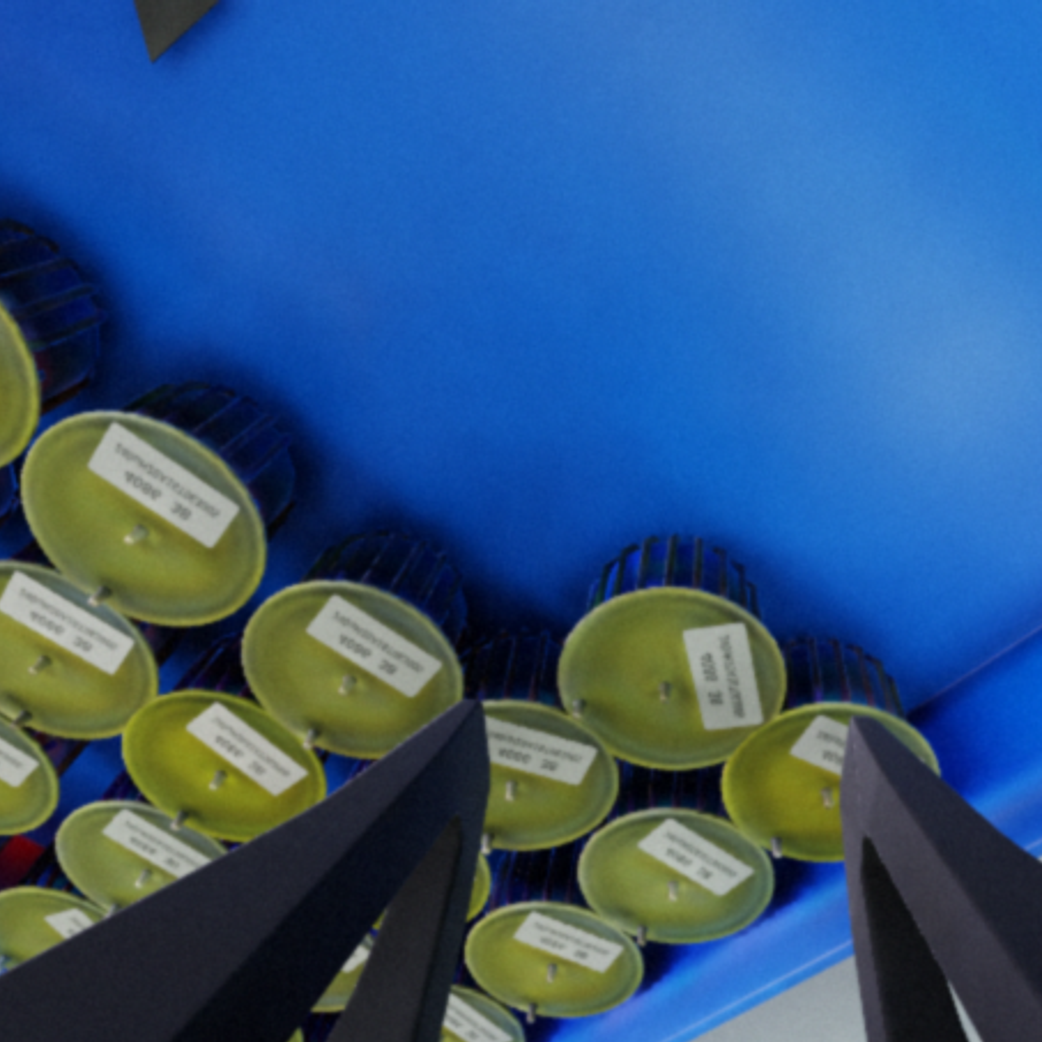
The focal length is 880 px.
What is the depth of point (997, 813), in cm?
14.2
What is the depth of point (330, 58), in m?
0.121
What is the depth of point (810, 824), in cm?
15.2
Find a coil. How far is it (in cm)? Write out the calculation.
Pixel: (682, 656)
Edges: (633, 763), (727, 559)
Size in pixels = sqrt((727 - 633)^2 + (763 - 559)^2) = 225 px
Real size ≈ 3.8 cm
Distance = focal length * real size / size in pixels = 880 * 3.8 / 225 = 14.9 cm
